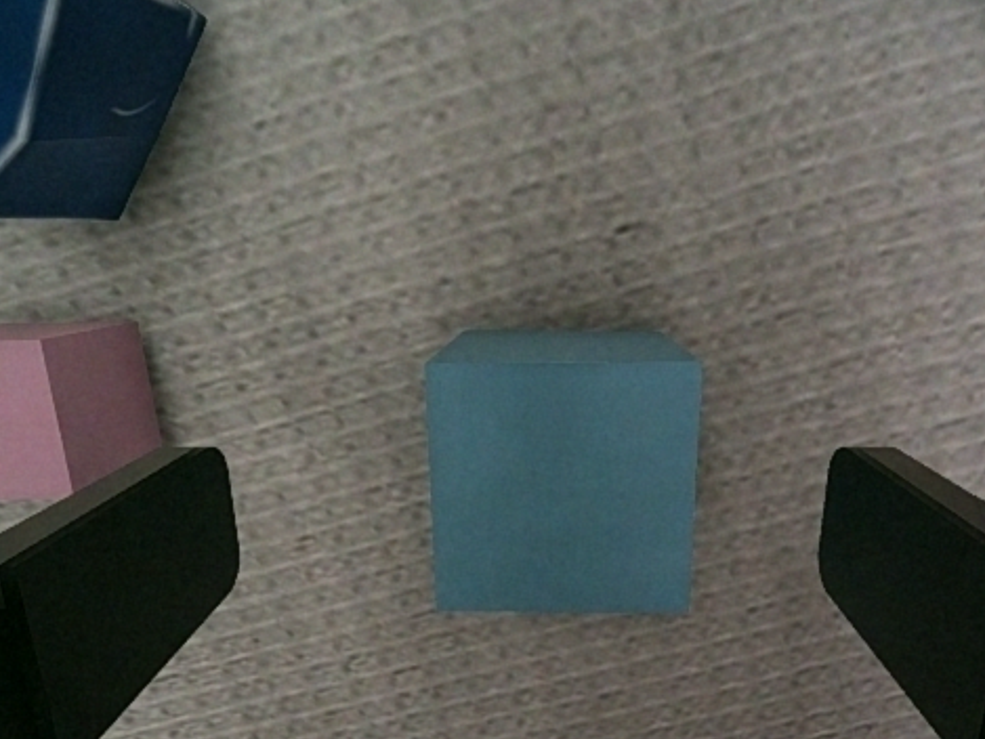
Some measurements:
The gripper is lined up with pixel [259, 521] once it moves 7.7 cm to the left and 3.8 cm down.
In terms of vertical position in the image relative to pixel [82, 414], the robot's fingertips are further down.
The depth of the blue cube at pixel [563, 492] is 12.4 cm.
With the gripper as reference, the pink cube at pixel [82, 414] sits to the left.
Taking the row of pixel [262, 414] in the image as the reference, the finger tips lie below it.
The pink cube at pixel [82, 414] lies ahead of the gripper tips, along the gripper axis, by 4.8 cm.
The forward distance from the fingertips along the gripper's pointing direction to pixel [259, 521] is 7.3 cm.
